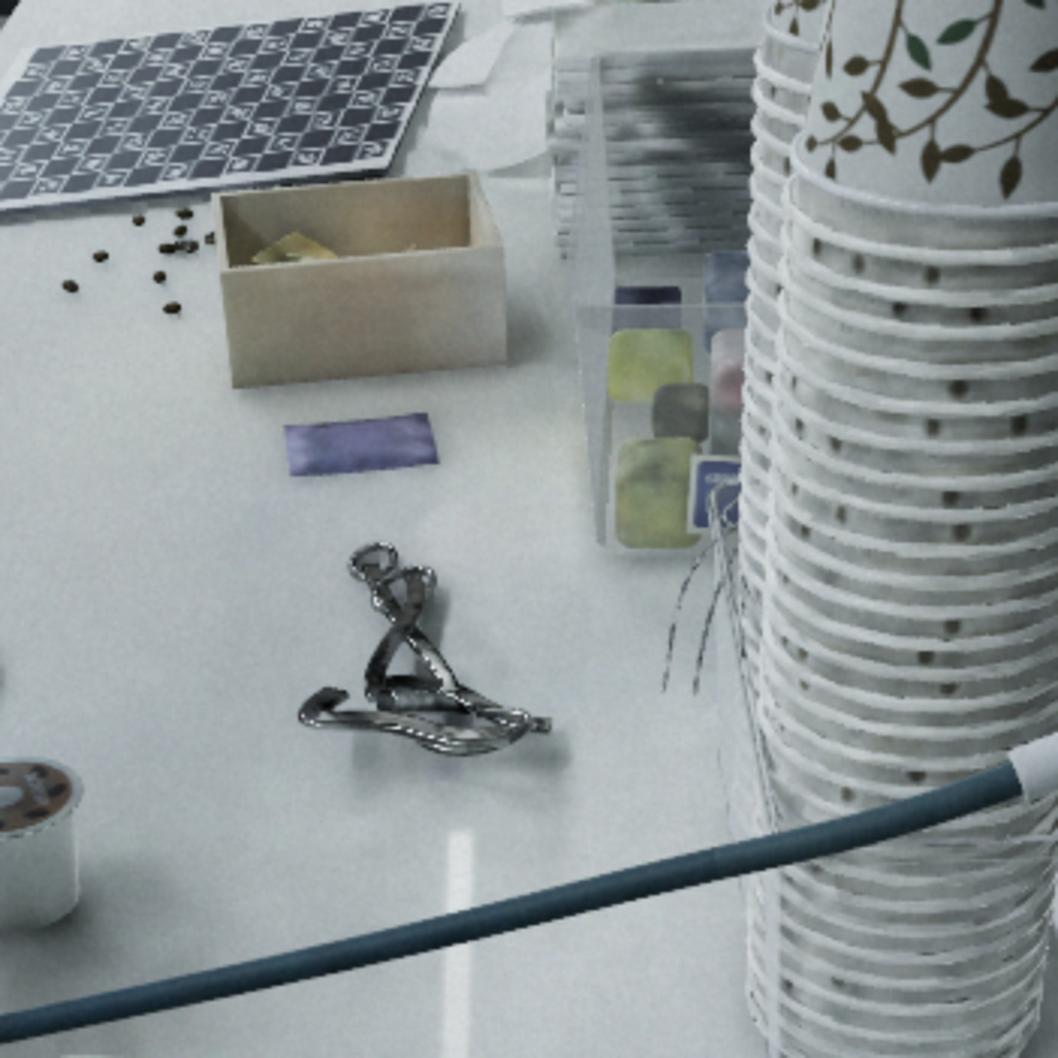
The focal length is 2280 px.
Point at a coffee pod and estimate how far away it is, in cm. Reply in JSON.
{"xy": [31, 866], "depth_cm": 76.6}
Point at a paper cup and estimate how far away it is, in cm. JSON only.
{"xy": [947, 94], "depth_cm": 52.4}
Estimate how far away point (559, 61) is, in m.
1.214
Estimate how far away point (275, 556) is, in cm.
100.4
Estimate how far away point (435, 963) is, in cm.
75.5
